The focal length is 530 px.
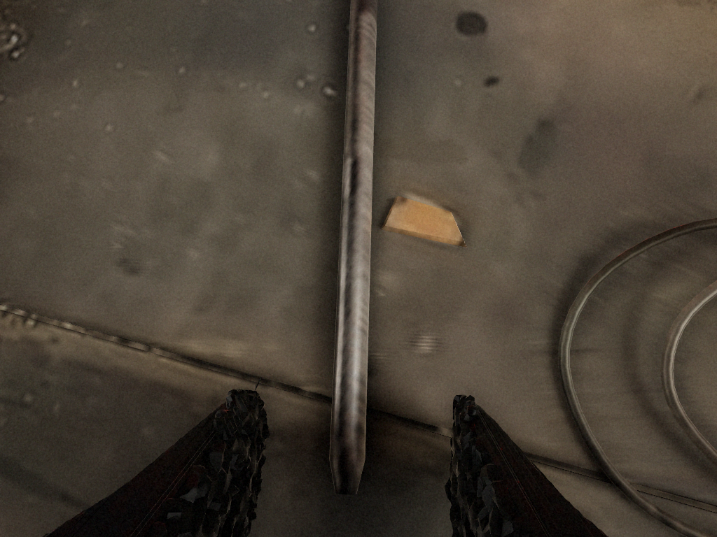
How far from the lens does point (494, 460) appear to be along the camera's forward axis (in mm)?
73

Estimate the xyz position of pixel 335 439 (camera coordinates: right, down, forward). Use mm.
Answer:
(-4, 32, 99)

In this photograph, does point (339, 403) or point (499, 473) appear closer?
point (499, 473)

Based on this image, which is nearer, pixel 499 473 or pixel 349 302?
pixel 499 473

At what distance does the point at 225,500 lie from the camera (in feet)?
0.254

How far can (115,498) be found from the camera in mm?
60

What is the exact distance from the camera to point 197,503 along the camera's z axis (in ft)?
0.220

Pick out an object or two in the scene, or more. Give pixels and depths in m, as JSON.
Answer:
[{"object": "metal rod", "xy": [351, 259], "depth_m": 0.109}, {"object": "open metal ring", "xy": [631, 253], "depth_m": 0.109}]

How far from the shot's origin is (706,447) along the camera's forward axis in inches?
3.83

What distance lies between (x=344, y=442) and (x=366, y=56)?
87 millimetres

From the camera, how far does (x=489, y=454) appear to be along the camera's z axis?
75 millimetres

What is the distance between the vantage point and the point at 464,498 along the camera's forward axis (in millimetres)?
83

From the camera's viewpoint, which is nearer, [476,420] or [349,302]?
[476,420]

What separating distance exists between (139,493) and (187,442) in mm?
13

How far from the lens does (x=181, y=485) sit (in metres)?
0.064

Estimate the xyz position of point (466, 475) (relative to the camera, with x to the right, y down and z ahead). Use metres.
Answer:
(0.017, 0.032, 0.082)

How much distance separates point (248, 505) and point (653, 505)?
73 mm
